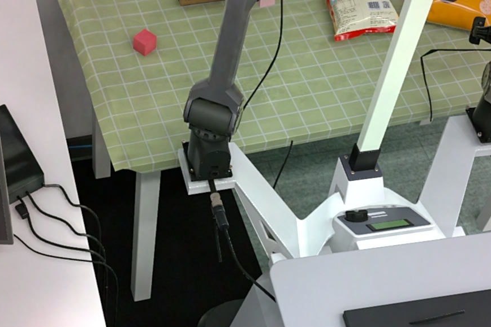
How far into the scene is the red cube @ (140,43), counting from the camera?

1.97 m

The red cube @ (140,43) width?

0.05 m

